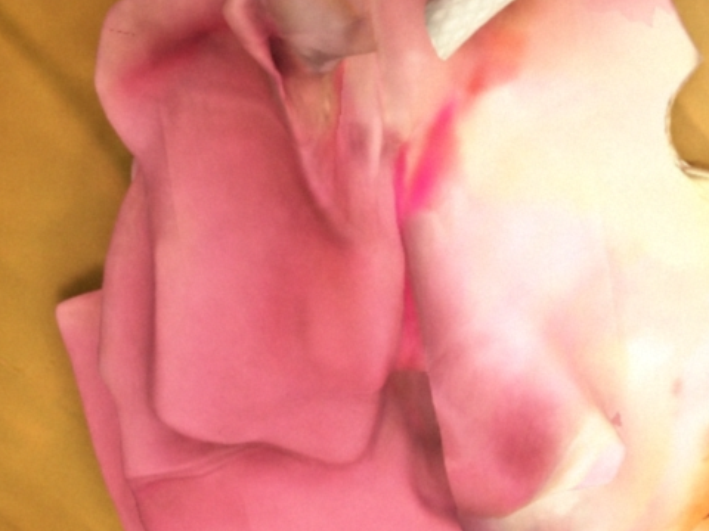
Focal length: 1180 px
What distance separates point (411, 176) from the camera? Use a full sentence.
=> Seen from the camera, point (411, 176) lies at a depth of 10.6 in.
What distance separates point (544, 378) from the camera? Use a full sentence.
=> Seen from the camera, point (544, 378) lies at a depth of 10.9 in.
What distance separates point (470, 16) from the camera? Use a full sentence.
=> Seen from the camera, point (470, 16) lies at a depth of 10.4 in.
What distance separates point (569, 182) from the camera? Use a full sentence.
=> Seen from the camera, point (569, 182) lies at a depth of 11.4 in.
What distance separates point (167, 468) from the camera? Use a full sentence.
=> Seen from the camera, point (167, 468) lies at a depth of 9.5 in.
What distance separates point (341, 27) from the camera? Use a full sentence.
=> Seen from the camera, point (341, 27) lies at a depth of 8.1 in.
